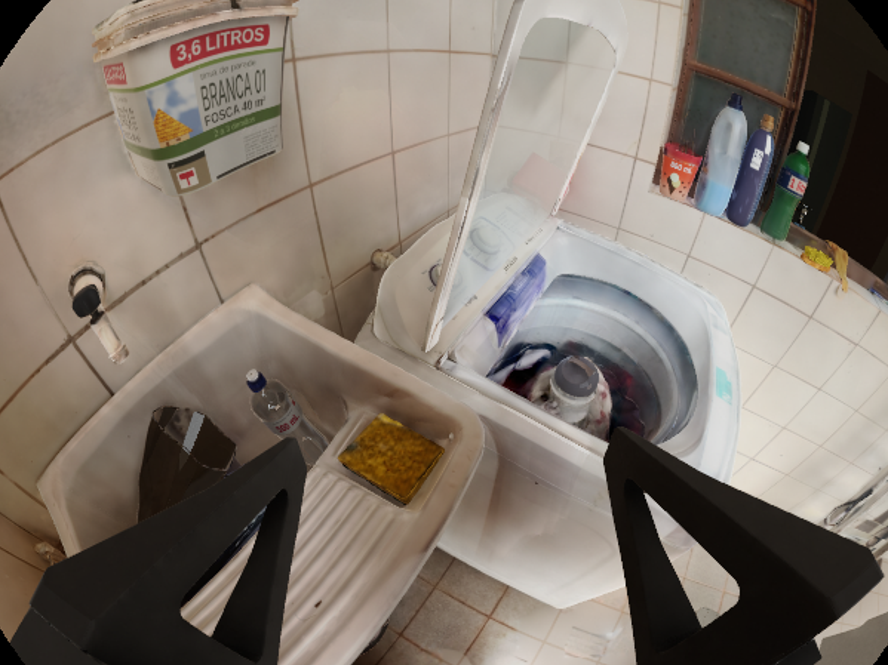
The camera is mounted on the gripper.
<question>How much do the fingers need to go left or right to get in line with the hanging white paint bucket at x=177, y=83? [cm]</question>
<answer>20.5 cm left to line up with the hanging white paint bucket at x=177, y=83.</answer>
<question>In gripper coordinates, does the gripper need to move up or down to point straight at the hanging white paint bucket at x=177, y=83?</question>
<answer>In the gripper's frame, the vertical direction toward the hanging white paint bucket at x=177, y=83 is up.</answer>
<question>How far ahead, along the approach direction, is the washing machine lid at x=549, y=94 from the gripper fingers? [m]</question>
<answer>About 0.393 m.</answer>
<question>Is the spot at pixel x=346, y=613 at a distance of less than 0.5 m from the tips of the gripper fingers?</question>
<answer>Yes</answer>
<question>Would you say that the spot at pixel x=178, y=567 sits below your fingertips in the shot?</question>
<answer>Yes.</answer>
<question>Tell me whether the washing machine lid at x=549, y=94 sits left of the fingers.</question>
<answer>No</answer>
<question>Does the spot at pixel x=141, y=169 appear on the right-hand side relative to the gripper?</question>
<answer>No</answer>
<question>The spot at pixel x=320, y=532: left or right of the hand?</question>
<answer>Left, that's it.</answer>
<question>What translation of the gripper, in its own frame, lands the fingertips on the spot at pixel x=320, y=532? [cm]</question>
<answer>The fingertips will meet the spot at pixel x=320, y=532 after a gripper-frame move of 13.2 cm left, 24.9 cm down and 11.7 cm forward.</answer>
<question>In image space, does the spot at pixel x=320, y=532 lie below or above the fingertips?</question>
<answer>In the frame, the spot at pixel x=320, y=532 is below the fingertips.</answer>
